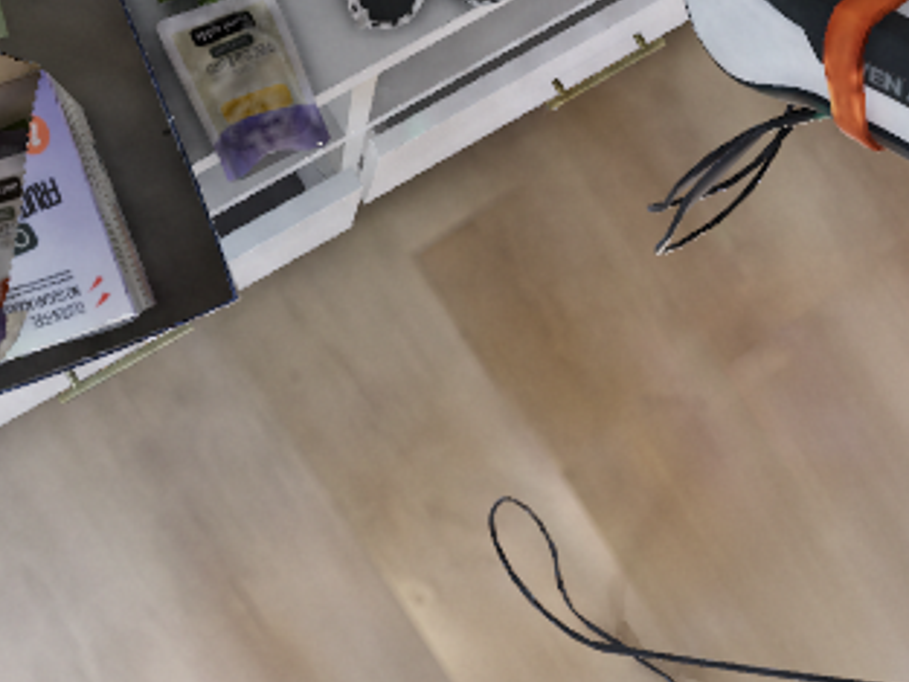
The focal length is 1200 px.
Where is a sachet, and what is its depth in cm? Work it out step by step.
Pixel: (265, 74)
Edge pixels: (186, 89), (293, 43)
Size in the image = sqrt((293 - 186)**2 + (89 - 43)**2) = 116 px
Real size ~ 7.5 cm
Depth = focal length * real size / size in the image = 1200 * 7.5 / 116 = 77.6 cm
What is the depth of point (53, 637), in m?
1.299
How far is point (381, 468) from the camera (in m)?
1.357
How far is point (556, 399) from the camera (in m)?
1.388
